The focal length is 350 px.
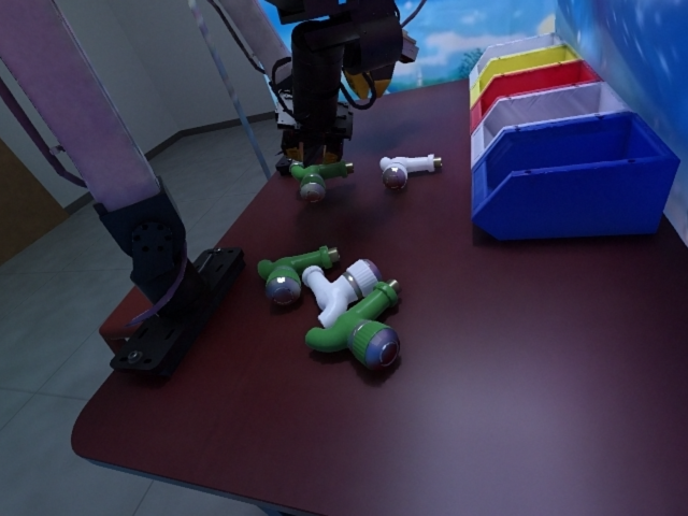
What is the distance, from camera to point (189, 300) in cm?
41.8

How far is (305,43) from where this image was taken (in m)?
0.364

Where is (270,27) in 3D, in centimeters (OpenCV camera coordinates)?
(-13.1, -41.3, 63.2)

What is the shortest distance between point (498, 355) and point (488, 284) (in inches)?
3.40

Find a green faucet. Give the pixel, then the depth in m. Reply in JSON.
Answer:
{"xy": [370, 347], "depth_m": 0.295}

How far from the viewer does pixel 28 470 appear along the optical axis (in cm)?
125.6

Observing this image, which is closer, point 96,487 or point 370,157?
point 370,157

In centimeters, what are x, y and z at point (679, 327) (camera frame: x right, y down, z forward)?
(27.0, 5.6, 27.2)

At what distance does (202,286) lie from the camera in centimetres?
43.5

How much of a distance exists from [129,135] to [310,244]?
24.9 centimetres

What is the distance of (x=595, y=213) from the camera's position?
13.85 inches

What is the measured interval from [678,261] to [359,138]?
0.608 metres

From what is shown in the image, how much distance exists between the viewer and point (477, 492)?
0.228 metres

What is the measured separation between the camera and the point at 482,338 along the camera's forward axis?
0.314 meters

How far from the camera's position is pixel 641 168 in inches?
12.31

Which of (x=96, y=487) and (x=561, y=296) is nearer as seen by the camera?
(x=561, y=296)

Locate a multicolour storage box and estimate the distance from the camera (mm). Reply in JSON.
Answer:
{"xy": [544, 153], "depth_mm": 429}

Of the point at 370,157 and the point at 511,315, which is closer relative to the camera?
the point at 511,315

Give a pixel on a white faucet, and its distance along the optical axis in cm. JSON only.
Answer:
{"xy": [370, 274], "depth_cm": 37.2}

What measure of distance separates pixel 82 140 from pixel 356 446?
346 mm
